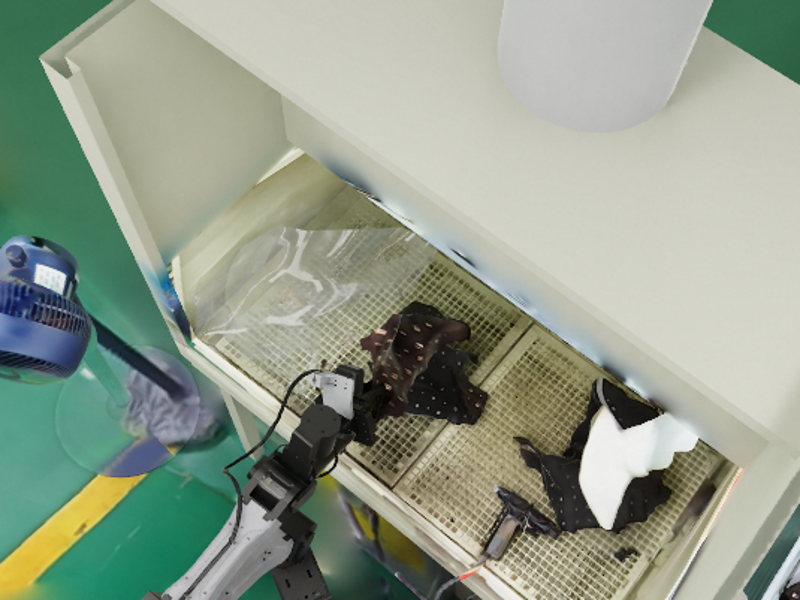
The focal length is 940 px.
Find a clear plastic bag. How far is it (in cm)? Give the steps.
Location: (257, 289)
Edges: (283, 226), (337, 334)
Size in pixels = sqrt((337 - 283)^2 + (334 - 226)^2) = 121 px
Actual size: about 23.6 cm
Distance from the camera = focal length * actual size / size in pixels = 940 * 23.6 / 121 = 183.3 cm
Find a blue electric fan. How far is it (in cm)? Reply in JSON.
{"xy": [138, 397], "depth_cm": 248.0}
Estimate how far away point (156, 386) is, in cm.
251.7
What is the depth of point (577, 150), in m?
1.075
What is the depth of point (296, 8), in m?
1.132
